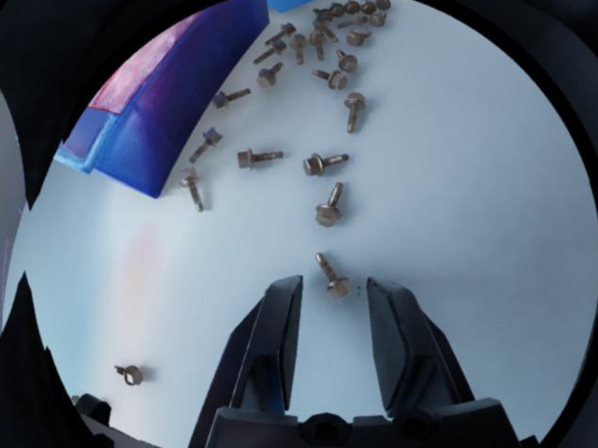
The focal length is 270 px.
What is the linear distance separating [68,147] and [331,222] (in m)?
0.166

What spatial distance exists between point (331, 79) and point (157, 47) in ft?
0.274

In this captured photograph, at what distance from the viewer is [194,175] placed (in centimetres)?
11.3

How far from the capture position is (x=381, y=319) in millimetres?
75

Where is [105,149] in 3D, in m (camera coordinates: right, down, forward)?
(-0.071, -0.028, 0.077)

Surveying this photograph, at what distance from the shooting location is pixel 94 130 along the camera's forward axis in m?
0.133

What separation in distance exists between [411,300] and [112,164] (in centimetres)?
11.4

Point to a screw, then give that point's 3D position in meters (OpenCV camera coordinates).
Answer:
(343, 290), at (0.017, 0.025, 0.098)

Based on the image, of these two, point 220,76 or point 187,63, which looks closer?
point 187,63

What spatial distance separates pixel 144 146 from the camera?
0.321 ft

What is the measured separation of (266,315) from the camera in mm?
63

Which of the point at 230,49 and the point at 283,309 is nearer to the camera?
the point at 283,309

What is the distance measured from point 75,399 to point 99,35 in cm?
19.3

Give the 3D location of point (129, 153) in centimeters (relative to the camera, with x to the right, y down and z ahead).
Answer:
(-6.9, -2.9, 9.1)

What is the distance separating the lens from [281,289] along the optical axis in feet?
0.247

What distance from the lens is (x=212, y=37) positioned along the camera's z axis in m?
0.104

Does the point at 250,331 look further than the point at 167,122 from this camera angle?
No

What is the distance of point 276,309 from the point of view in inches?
2.60
